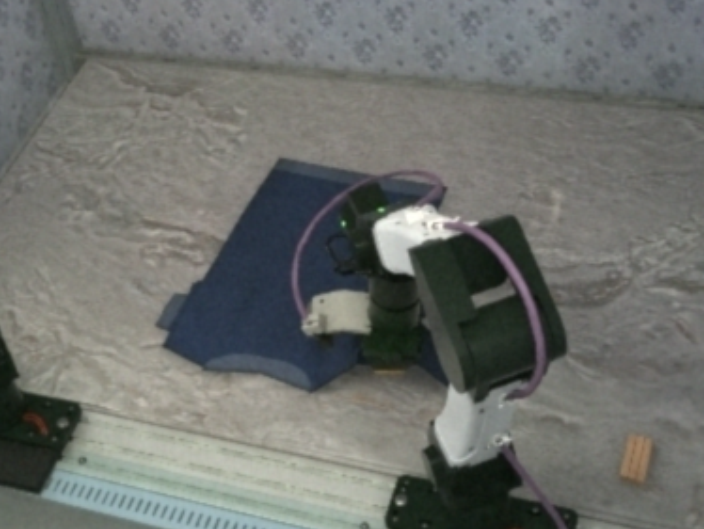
proximity winner the spot at x=36, y=351 vs the wooden strips at x=635, y=464: The wooden strips at x=635, y=464
which farther the spot at x=247, y=460 or the spot at x=433, y=166: The spot at x=433, y=166
distance camera to the spot at x=98, y=386: 1.44 metres
depth to the spot at x=663, y=324: 1.42 metres
the spot at x=104, y=400 → the wooden strips at x=635, y=464 length: 0.65 metres
the spot at x=98, y=386 → the spot at x=247, y=460 length: 0.24 metres
